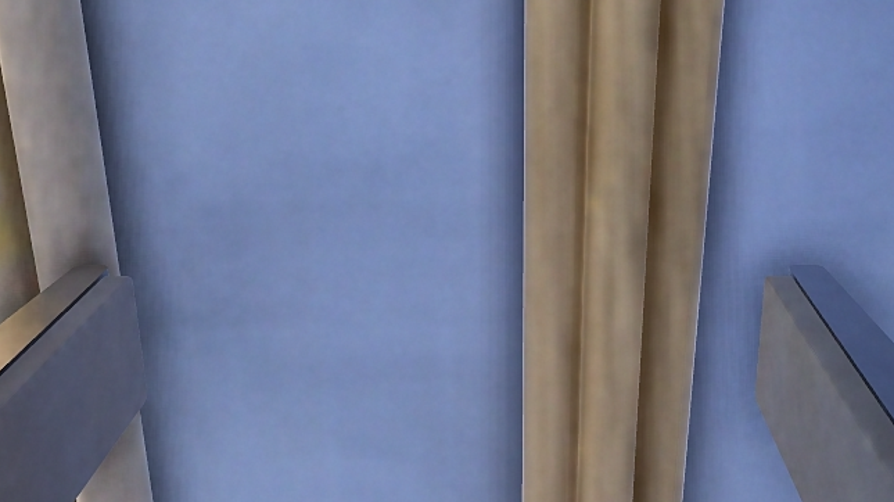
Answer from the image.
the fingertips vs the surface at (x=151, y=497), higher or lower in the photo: higher
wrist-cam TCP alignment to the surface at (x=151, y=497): left 4 centimeters, down 3 centimeters
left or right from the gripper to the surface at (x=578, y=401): right
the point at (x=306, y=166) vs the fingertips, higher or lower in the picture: higher
